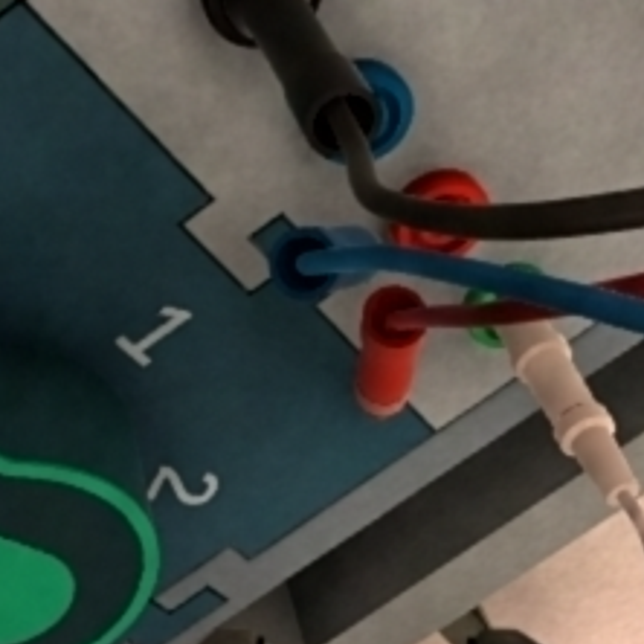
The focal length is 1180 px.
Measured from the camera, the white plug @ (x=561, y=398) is 6.4 inches away.
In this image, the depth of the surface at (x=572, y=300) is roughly 3.4 inches.
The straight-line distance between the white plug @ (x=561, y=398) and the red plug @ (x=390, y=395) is 0.9 inches.
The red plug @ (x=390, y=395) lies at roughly 6.4 inches from the camera.
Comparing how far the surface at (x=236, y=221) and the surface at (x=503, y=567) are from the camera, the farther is the surface at (x=503, y=567).
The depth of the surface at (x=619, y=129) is 6.5 inches.
